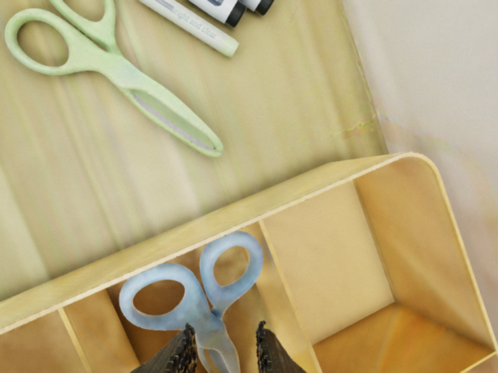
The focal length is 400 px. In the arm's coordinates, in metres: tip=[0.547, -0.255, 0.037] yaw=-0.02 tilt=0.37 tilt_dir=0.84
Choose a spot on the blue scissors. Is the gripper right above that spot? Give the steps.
Blue scissors: at (209, 322)
Where the gripper would land: (215, 313)
Gap right in the image ~ -0.003 m
Gap up in the image ~ -0.002 m
Image right, in the arm's axes = (cos(yaw), sin(yaw)) = (cos(-0.02), sin(-0.02)) = (1.000, -0.020)
Image up, in the arm's axes = (-sin(yaw), cos(yaw)) = (0.020, 1.000)
Move = gap right * image right + gap up * image up = -0.003 * (1.000, -0.020) + (-0.002) * (0.020, 1.000) = (-0.003, -0.002) m
New position = tip + move = (0.547, -0.255) + (-0.003, -0.002) = (0.544, -0.257) m
Distance to move = sqrt((-0.003)**2 + (-0.002)**2) = 0.004 m
Lined up (within 0.02 m)? 0.004 < 0.02, so yes
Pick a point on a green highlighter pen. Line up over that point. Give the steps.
Green highlighter pen: at (224, 41)
Where the gripper would land: (215, 313)
Gap right in the image ~ 0.012 m
Gap up in the image ~ 0.140 m
Image right, in the arm's axes = (cos(yaw), sin(yaw)) = (cos(-0.02), sin(-0.02)) = (1.000, -0.020)
Image up, in the arm's axes = (-sin(yaw), cos(yaw)) = (0.020, 1.000)
Move = gap right * image right + gap up * image up = 0.012 * (1.000, -0.020) + 0.140 * (0.020, 1.000) = (0.015, 0.140) m
New position = tip + move = (0.547, -0.255) + (0.015, 0.140) = (0.562, -0.115) m
Distance to move = sqrt(0.015**2 + 0.140**2) = 0.141 m
Lined up before moving (within 0.02 m)? 0.141 >= 0.02, so no
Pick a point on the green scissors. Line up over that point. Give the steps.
Green scissors: at (175, 111)
Where the gripper would land: (215, 313)
Gap right in the image ~ -0.015 m
Gap up in the image ~ 0.101 m
Image right, in the arm's axes = (cos(yaw), sin(yaw)) = (cos(-0.02), sin(-0.02)) = (1.000, -0.020)
Image up, in the arm's axes = (-sin(yaw), cos(yaw)) = (0.020, 1.000)
Move = gap right * image right + gap up * image up = -0.015 * (1.000, -0.020) + 0.101 * (0.020, 1.000) = (-0.013, 0.101) m
New position = tip + move = (0.547, -0.255) + (-0.013, 0.101) = (0.534, -0.154) m
Distance to move = sqrt((-0.013)**2 + 0.101**2) = 0.102 m
Lined up before moving (within 0.02 m)? 0.102 >= 0.02, so no
